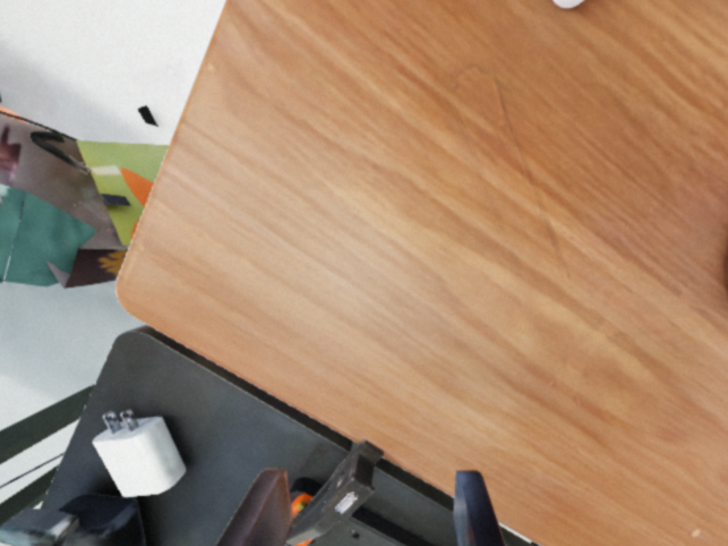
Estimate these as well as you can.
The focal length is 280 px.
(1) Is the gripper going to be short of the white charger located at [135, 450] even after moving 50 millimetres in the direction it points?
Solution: yes
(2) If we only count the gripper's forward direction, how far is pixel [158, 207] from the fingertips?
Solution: roughly 90 millimetres
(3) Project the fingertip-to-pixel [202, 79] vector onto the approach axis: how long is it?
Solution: roughly 89 millimetres
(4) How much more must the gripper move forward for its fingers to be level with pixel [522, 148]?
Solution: roughly 86 millimetres
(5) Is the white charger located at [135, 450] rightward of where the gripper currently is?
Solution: no
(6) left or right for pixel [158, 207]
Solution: left
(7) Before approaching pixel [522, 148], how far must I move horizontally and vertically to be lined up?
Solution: 66 millimetres right, then 112 millimetres up
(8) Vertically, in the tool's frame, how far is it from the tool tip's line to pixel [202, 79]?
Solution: 141 millimetres up
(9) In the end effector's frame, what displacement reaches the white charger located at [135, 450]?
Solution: 168 millimetres left, then 65 millimetres down, then 87 millimetres forward
